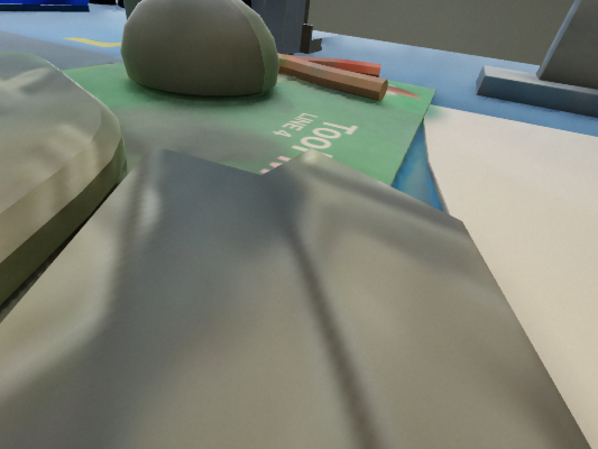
Which lies at a shorter distance from the camera: the spot at <260, 239> or the red handled pliers at pixel <346, 75>? Use a full sentence.
Depth-wise, of the spot at <260, 239> and the red handled pliers at pixel <346, 75>, the nearer is the spot at <260, 239>.
Now find how far the spot at <101, 127> is from the red handled pliers at pixel <346, 75>. In centimetres, please. Use a full sentence.
The estimated distance from the spot at <101, 127> to the red handled pliers at pixel <346, 75> is 14.1 centimetres.
What's the camera's distance to the spot at <551, 317>? In centimetres, please. Tell me briefly.
The spot at <551, 317> is at a depth of 6.5 centimetres.
Which sits closer to the camera, the spot at <101, 127> or the spot at <480, 133>, in this frame? Use a full sentence.
Comparing the spot at <101, 127> with the spot at <480, 133>, the nearer to the camera is the spot at <101, 127>.
How far away does the spot at <272, 84> sit from the point where this was shot? In centimetres, please. Use a full sentence.
From the lens, the spot at <272, 84> is about 16.4 centimetres away.
How far into the scene is the spot at <368, 382>, counting from the camera? In centimetres, please. Use a full sentence.
The camera sees the spot at <368, 382> at a depth of 3.7 centimetres.
